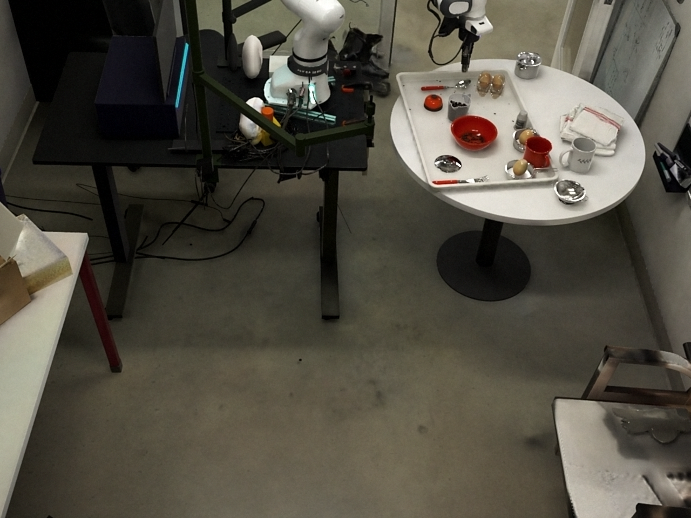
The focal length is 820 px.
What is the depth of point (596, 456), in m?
2.42
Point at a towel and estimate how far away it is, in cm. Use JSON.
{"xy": [604, 127], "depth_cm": 286.2}
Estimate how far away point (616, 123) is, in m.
2.88
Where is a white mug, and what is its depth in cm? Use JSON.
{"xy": [580, 162], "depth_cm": 276.2}
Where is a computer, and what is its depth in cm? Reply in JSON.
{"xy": [146, 101], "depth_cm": 257.3}
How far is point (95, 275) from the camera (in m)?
3.33
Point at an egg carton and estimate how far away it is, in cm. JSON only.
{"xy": [492, 84], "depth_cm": 301.3}
